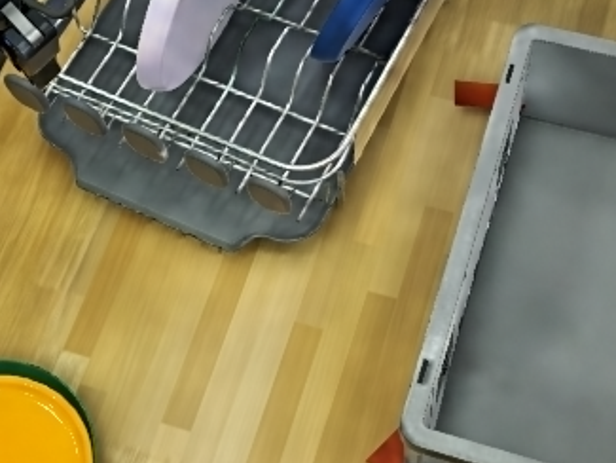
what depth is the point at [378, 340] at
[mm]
1121 millimetres
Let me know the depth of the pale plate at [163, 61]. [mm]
1059 millimetres
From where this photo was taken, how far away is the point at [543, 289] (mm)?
1137 millimetres
